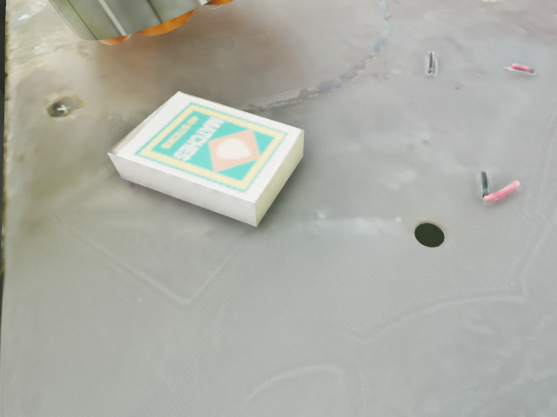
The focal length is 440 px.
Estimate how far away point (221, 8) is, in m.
0.215
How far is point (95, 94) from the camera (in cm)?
17.6
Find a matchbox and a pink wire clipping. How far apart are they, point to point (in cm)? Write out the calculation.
Matchbox: pixel (244, 175), depth: about 13.0 cm
Pink wire clipping: pixel (493, 196), depth: about 13.6 cm
Gap across the image: about 7.8 cm
Depth gap = 13.6 - 13.0 = 0.6 cm
Total distance = sqrt(gap across the image^2 + depth gap^2) = sqrt(7.8^2 + 0.6^2) = 7.8 cm
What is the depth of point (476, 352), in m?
0.109
